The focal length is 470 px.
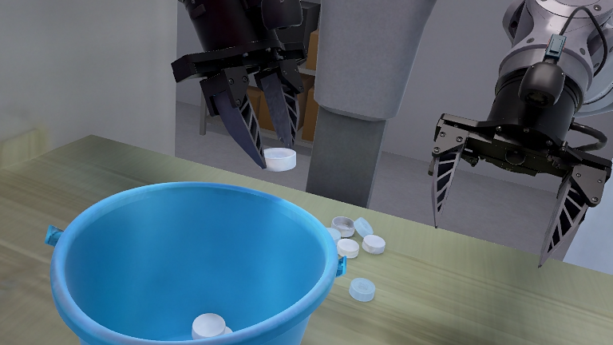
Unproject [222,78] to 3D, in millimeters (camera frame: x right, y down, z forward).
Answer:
(-69, -77, 381)

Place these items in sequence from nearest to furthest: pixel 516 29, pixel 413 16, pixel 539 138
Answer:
pixel 539 138 → pixel 516 29 → pixel 413 16

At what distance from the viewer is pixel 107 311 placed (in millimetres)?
409

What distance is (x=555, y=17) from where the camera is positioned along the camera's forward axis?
0.43m

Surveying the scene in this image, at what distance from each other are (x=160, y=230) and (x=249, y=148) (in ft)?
0.39

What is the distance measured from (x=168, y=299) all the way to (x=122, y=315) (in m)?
0.05

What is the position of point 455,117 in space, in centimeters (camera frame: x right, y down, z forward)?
(13.3, -4.9, 41.8)

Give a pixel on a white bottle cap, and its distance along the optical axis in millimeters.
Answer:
(369, 243), 688 millimeters

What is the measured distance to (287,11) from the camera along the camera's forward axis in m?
0.36

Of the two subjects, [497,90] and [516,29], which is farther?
[516,29]

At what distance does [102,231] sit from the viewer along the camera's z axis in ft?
1.28

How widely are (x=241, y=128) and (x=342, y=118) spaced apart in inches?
16.90

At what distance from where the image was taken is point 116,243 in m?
0.41

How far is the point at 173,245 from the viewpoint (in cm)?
45.1

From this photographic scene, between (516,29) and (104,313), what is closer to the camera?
(104,313)

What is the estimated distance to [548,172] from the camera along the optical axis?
401 mm

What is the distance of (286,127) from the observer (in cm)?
43.5

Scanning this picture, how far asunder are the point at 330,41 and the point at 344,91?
82 mm
